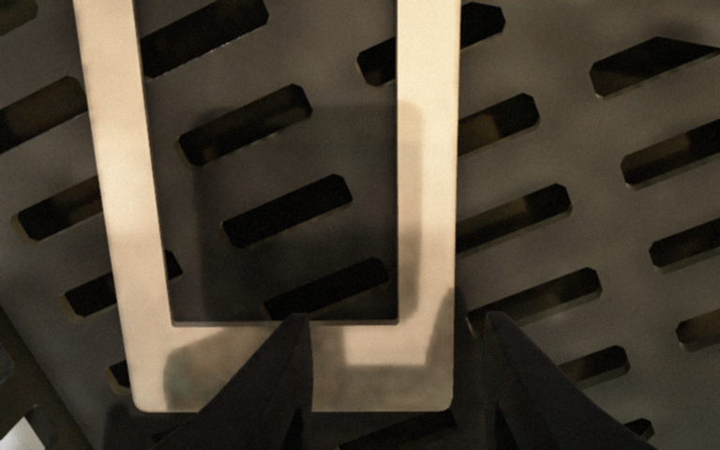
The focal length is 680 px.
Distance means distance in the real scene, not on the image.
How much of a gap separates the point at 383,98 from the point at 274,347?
0.060 m

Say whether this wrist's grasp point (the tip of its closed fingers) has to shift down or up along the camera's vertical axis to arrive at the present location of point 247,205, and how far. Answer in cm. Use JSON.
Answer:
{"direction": "up", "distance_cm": 2.4}

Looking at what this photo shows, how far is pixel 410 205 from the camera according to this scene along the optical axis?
0.456 feet

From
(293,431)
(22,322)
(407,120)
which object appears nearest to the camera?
(293,431)

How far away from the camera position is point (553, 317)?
0.150 metres

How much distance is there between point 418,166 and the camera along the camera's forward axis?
0.447 feet

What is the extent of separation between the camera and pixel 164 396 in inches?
6.17

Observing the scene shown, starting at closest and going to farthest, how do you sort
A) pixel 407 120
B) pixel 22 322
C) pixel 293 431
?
1. pixel 293 431
2. pixel 407 120
3. pixel 22 322

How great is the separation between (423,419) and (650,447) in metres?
0.134

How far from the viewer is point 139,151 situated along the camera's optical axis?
138 mm

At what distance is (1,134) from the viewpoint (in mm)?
178

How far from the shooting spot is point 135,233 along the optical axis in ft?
0.473

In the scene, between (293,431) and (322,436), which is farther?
(322,436)

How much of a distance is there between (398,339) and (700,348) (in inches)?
2.65

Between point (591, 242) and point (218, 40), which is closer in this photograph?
point (591, 242)

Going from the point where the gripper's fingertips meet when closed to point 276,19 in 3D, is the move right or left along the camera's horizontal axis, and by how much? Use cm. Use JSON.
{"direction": "left", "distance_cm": 2.3}

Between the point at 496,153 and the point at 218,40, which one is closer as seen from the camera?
the point at 496,153

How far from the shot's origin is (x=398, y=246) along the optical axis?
0.142 meters

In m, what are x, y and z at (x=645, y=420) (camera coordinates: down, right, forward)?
(0.056, 0.082, 0.195)

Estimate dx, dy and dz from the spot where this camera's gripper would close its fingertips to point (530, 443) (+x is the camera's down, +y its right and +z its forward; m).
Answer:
(0.006, 0.014, -0.035)

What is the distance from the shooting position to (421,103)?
5.21 inches

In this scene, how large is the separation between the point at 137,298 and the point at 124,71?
4.9 cm

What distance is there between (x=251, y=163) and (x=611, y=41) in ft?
0.247

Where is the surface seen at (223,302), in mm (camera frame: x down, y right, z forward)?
(17, -30, 152)

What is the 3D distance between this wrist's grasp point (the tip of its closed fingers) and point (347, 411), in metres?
0.047

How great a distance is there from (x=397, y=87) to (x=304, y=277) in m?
0.046

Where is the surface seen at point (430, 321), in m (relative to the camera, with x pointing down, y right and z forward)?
(0.021, 0.015, 0.147)
